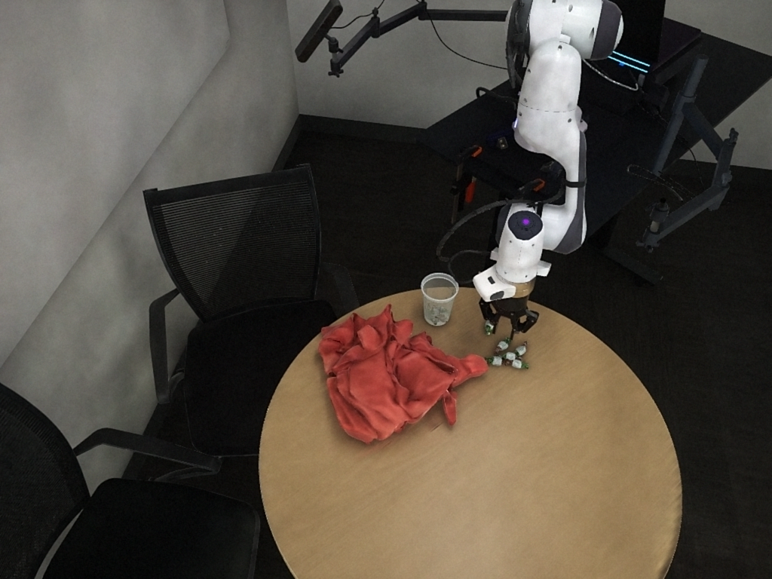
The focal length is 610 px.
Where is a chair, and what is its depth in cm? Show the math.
Position in the image: (219, 246)
Opposite edges: (149, 331), (357, 298)
Span in pixels = sqrt((357 - 149)^2 + (331 - 298)^2) = 211 px
True span ≈ 57.9 cm
Distance = focal length * true span / span in pixels = 610 * 57.9 / 211 = 167.4 cm
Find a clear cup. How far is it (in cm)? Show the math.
Position in the image: (442, 303)
Opposite edges: (439, 272), (439, 325)
Span in pixels = 325 - 272 = 53 px
True span ≈ 13.6 cm
Distance = focal length * true span / span in pixels = 610 * 13.6 / 53 = 156.5 cm
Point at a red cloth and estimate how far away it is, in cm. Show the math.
Position in the image: (418, 376)
Opposite edges: (328, 387), (453, 356)
Span in pixels = sqrt((453 - 328)^2 + (387 - 356)^2) = 129 px
True span ≈ 29.7 cm
Distance = focal length * true span / span in pixels = 610 * 29.7 / 129 = 140.4 cm
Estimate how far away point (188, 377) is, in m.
1.752
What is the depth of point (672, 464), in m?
1.322
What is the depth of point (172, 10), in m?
1.803
